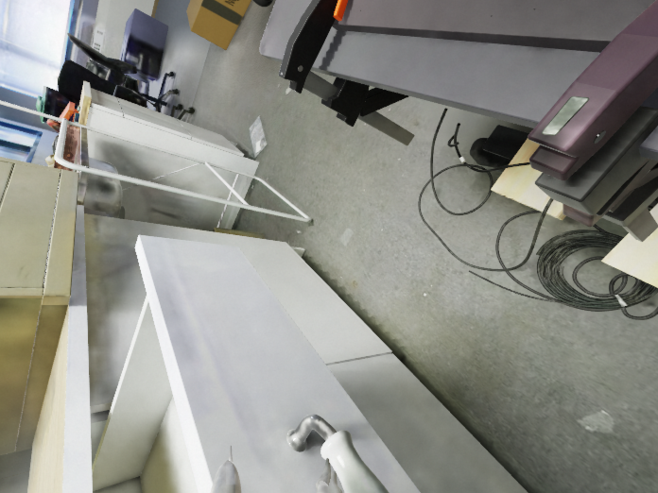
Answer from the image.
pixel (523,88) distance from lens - 20.6 cm
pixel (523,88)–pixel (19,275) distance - 66.9 cm
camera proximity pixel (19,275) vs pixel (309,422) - pixel (309,422)
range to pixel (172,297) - 23.5 cm
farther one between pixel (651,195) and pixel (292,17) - pixel (292,17)
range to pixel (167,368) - 19.4 cm
